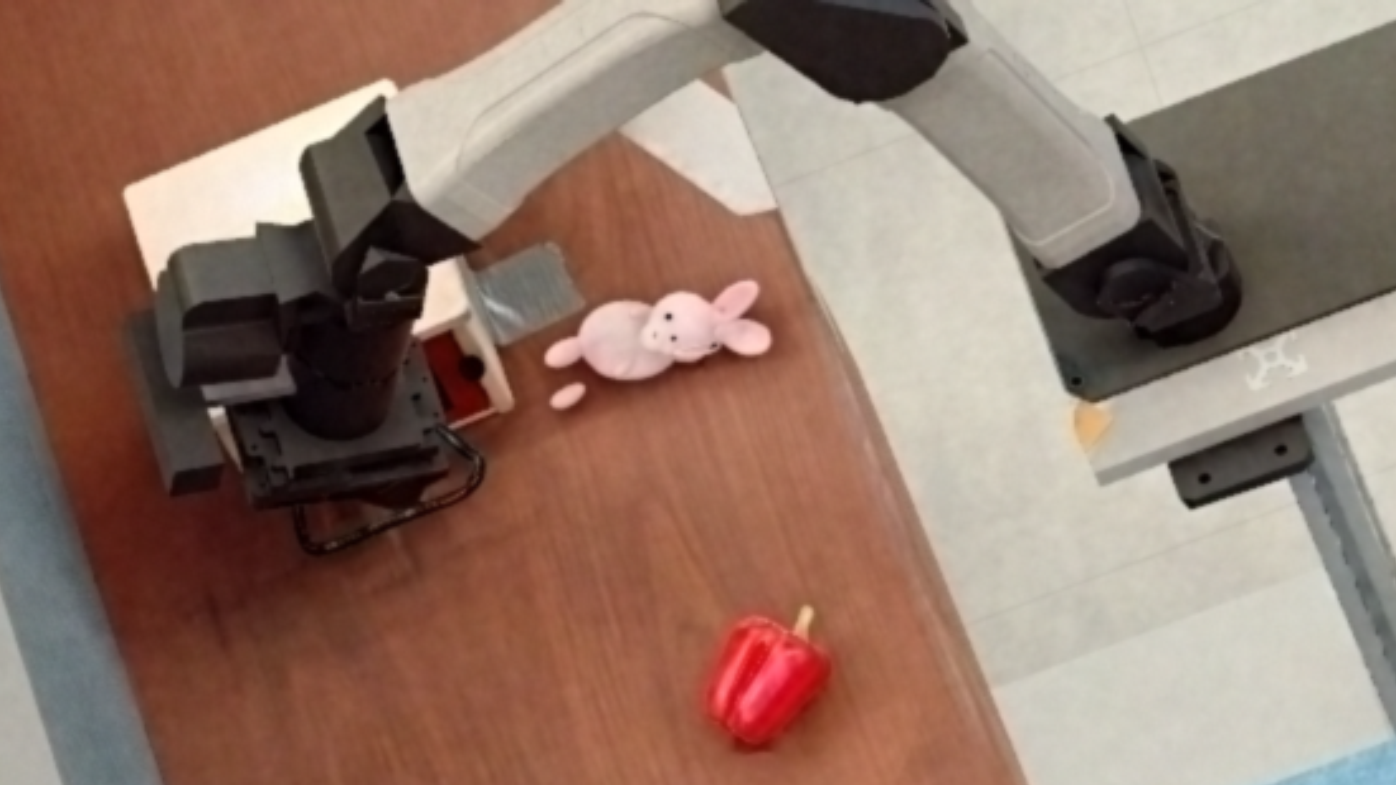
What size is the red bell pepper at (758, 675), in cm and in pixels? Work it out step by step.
Physical size ~ 7.0 cm
Opposite edges: (714, 723), (810, 622)
Size in the image = sqrt((810 - 714)**2 + (723 - 622)**2) = 139 px
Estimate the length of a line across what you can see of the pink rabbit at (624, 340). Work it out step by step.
Physical size ~ 10.4 cm
Opposite edges: (547, 353), (749, 321)
Size in the image = sqrt((749 - 547)**2 + (353 - 321)**2) = 205 px
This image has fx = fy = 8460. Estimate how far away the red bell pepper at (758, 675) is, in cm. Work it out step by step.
Depth = focal length * physical size / size in the image = 8460 * 7.0 / 139 = 426.0 cm
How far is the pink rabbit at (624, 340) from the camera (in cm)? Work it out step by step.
Depth = focal length * physical size / size in the image = 8460 * 10.4 / 205 = 429.2 cm
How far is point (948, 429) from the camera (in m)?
5.115
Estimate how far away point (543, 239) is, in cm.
435.3
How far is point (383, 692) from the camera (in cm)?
425.0
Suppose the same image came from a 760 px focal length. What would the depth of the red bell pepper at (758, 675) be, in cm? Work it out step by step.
Depth = focal length * physical size / size in the image = 760 * 7.0 / 139 = 38.3 cm
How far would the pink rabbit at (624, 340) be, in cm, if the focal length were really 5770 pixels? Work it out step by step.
Depth = focal length * physical size / size in the image = 5770 * 10.4 / 205 = 292.7 cm
